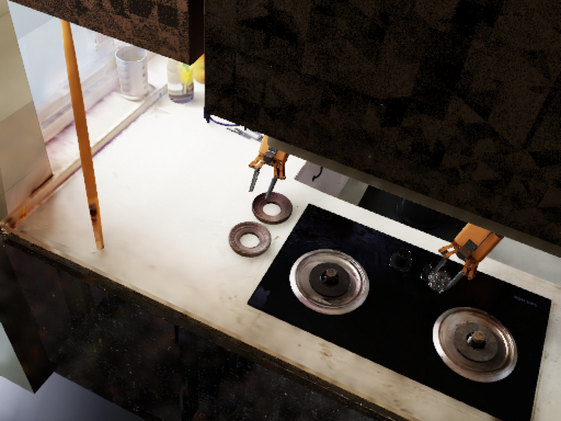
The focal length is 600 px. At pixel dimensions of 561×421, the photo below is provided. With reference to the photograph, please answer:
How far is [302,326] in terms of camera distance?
4.938 feet

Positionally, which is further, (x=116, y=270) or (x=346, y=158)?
(x=116, y=270)

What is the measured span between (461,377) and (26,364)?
56.03 inches

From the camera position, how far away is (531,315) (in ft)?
5.223

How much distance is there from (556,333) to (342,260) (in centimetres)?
58.9

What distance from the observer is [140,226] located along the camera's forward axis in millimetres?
1687

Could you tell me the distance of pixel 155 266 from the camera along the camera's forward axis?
5.238 feet

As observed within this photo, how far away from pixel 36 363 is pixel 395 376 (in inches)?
51.03

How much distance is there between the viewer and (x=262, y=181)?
1854mm

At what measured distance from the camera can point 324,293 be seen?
1.569m

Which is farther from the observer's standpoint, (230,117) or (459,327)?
(459,327)

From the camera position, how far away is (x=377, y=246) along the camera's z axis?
67.23 inches

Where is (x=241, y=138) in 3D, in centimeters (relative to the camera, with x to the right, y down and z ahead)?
(-12.9, -23.9, 198.2)

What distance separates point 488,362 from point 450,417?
0.610ft

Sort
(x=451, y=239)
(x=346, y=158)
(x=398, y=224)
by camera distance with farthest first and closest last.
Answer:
(x=451, y=239) → (x=398, y=224) → (x=346, y=158)

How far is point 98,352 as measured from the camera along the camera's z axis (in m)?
2.175

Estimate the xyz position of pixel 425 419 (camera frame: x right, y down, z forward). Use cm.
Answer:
(33.5, 48.1, 137.4)
